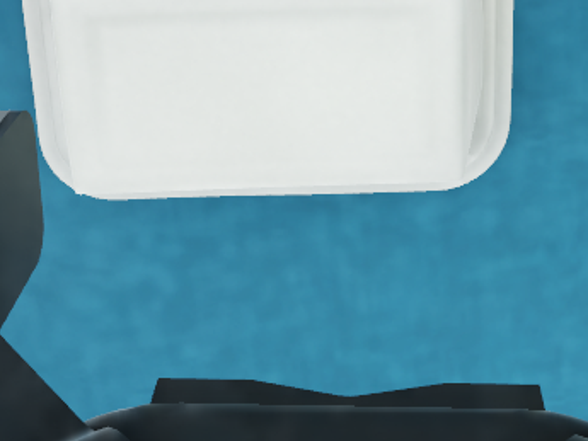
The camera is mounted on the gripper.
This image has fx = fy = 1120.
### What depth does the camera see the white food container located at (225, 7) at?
about 37.5 centimetres

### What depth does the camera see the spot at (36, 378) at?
about 8.2 centimetres

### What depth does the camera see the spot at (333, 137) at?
about 39.5 centimetres

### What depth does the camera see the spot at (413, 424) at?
about 8.6 centimetres

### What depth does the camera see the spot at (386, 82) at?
about 38.5 centimetres

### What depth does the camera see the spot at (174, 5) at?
about 37.5 centimetres

